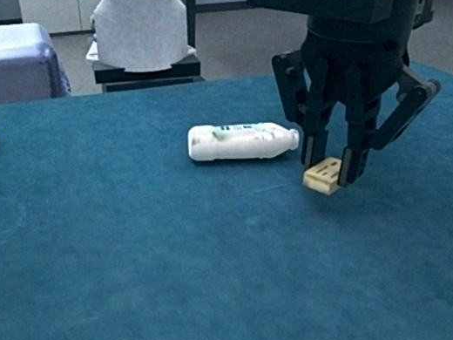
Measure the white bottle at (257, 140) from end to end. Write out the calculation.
Physical span: about 12.0 cm
Edge pixels: (188, 143), (298, 139)
Span in pixels = sqrt((298 - 188)^2 + (143 - 139)^2) = 110 px
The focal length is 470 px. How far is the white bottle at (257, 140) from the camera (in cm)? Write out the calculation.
Distance from the camera = focal length * physical span / span in pixels = 470 * 12.0 / 110 = 51.3 cm
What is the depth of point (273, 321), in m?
0.323
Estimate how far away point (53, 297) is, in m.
0.344
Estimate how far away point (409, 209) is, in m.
0.433
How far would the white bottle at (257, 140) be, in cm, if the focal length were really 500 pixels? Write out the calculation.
Distance from the camera = focal length * physical span / span in pixels = 500 * 12.0 / 110 = 54.5 cm
